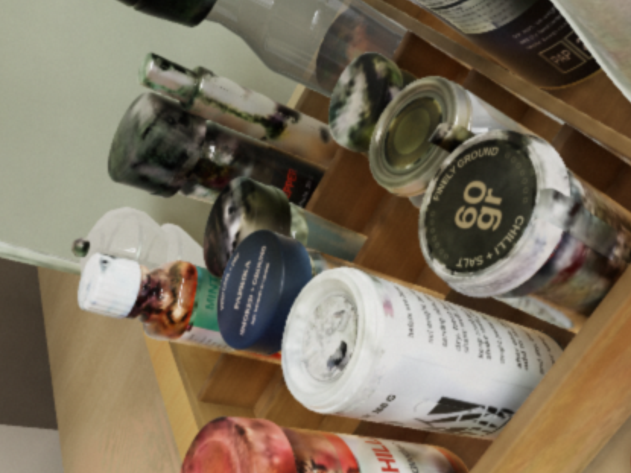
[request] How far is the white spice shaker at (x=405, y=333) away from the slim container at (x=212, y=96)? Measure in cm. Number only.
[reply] 18.6
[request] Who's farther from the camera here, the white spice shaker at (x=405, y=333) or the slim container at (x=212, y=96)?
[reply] slim container
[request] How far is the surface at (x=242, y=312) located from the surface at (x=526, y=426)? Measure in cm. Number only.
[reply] 11.9
